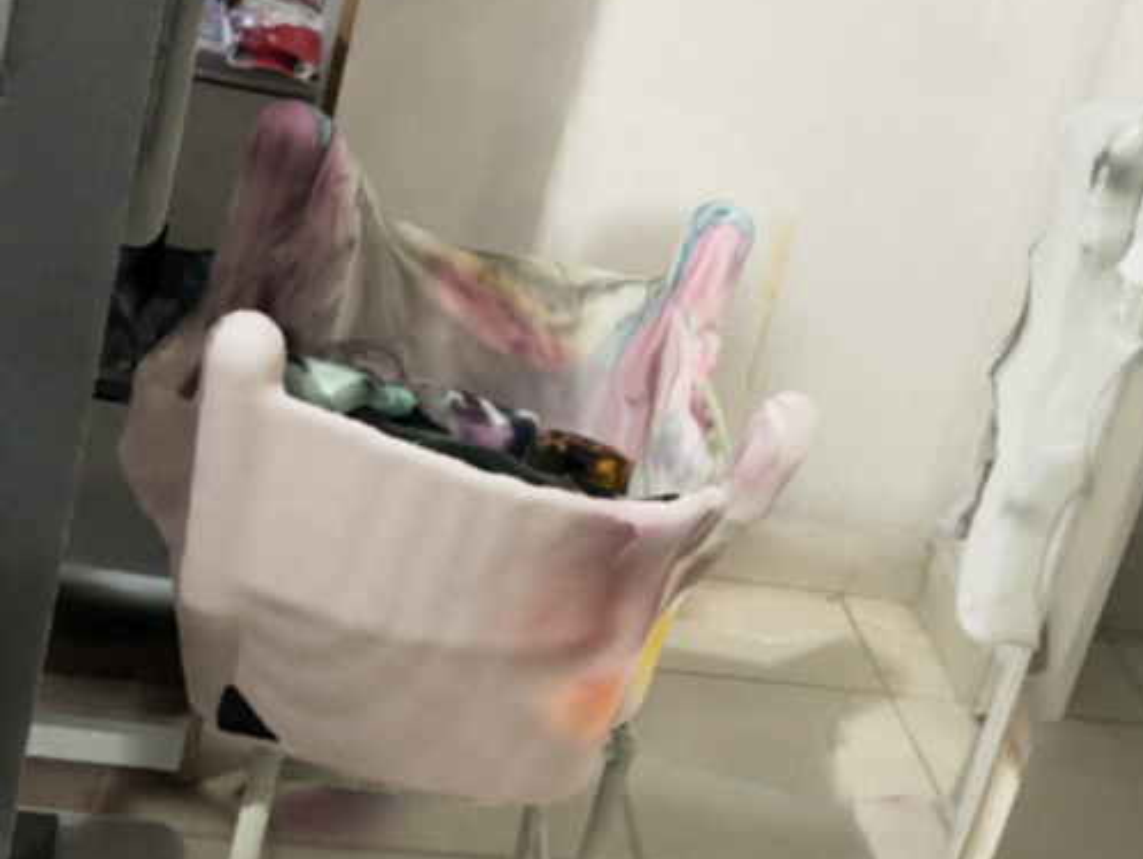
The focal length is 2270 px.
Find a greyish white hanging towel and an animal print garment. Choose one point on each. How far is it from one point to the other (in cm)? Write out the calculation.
Greyish white hanging towel: at (1077, 283), depth ≈ 233.5 cm
Animal print garment: at (565, 455), depth ≈ 220.9 cm
Offset in the image plane ≈ 54.5 cm
Depth offset = 233.5 − 220.9 = 12.6 cm
Distance = √(offset in the image plane² + depth offset²) = √(54.5² + 12.6²) = 55.9 cm
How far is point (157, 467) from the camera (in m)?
2.26
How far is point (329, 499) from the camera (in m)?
1.91
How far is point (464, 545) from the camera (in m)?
1.92
